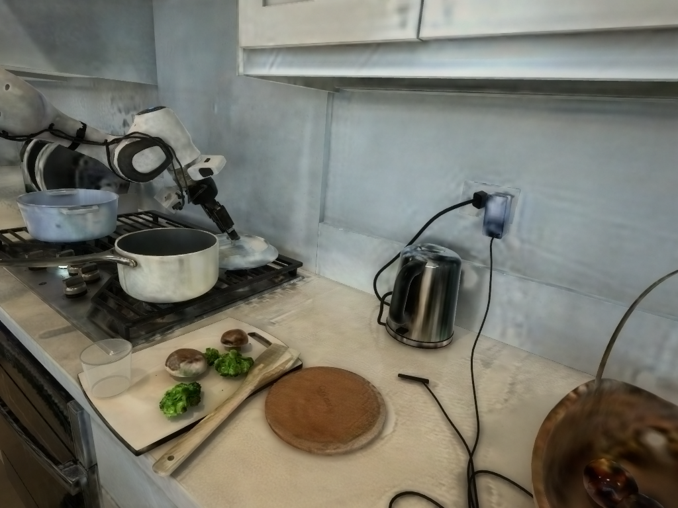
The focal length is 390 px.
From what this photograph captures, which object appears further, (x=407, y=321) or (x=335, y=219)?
(x=335, y=219)

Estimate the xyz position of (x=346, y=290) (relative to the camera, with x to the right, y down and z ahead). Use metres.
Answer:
(0.020, 0.097, 1.027)

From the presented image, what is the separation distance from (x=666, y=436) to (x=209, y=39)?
1.40 metres

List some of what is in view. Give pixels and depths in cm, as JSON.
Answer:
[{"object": "steel electric kettle", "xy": [422, 282], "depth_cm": 75.0}, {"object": "saucepan", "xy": [155, 268], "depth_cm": 73.1}, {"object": "dutch oven", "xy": [38, 208], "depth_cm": 100.5}, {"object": "round trivet", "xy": [318, 417], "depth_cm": 57.4}, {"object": "clear container", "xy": [112, 366], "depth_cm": 55.2}, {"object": "black cable", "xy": [468, 468], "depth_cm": 51.1}]

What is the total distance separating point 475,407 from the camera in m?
0.63

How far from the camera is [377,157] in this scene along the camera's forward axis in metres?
0.94

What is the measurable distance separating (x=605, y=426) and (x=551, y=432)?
0.16 metres

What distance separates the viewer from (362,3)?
0.54 meters

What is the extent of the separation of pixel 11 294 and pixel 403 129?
95.2 centimetres

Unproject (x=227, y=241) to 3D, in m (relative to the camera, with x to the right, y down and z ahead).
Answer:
(-0.315, -0.035, 1.097)

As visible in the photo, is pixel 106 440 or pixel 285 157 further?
pixel 285 157

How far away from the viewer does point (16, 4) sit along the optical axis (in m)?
1.03

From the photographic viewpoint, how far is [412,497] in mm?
470

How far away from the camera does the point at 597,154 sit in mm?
686

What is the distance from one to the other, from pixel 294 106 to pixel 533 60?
697 millimetres

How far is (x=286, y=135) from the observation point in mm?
1073

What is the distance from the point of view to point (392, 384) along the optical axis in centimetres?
67.2
